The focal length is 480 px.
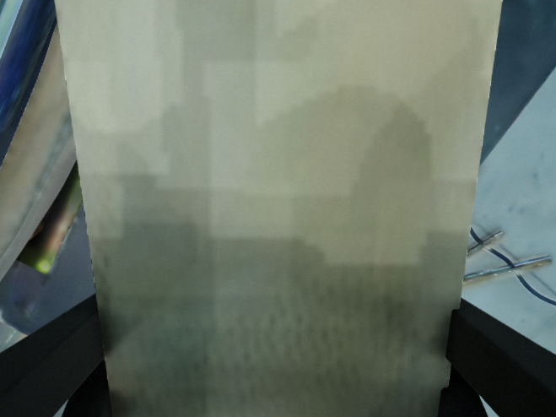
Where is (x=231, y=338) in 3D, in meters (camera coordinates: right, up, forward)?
(-0.008, -0.022, 0.084)

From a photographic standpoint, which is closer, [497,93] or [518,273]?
[497,93]

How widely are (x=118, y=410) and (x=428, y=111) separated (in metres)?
0.075

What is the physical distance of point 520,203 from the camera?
1265 mm

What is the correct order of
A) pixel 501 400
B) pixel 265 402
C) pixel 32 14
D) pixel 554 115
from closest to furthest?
pixel 501 400 → pixel 265 402 → pixel 32 14 → pixel 554 115

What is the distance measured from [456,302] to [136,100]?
0.061m

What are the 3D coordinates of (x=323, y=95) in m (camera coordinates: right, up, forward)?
(0.007, 0.016, 0.070)

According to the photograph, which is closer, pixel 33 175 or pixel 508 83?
pixel 33 175

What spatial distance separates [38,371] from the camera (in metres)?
0.063

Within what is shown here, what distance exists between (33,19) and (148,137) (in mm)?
378

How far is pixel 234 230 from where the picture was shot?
0.077 meters

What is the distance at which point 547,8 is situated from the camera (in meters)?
0.403

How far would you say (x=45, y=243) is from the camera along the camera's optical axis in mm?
475

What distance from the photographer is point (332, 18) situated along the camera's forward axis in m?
0.067

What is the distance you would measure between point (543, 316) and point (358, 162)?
59.56 inches

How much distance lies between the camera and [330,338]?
0.277ft

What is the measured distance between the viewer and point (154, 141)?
72 millimetres

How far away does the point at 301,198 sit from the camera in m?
0.076

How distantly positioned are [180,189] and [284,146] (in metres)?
0.018

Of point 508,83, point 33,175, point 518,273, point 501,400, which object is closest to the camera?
point 501,400

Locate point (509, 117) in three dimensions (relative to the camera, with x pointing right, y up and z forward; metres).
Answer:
(0.204, 0.080, 0.430)

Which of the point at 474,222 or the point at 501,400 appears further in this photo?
the point at 474,222

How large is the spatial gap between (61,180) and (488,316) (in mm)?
390
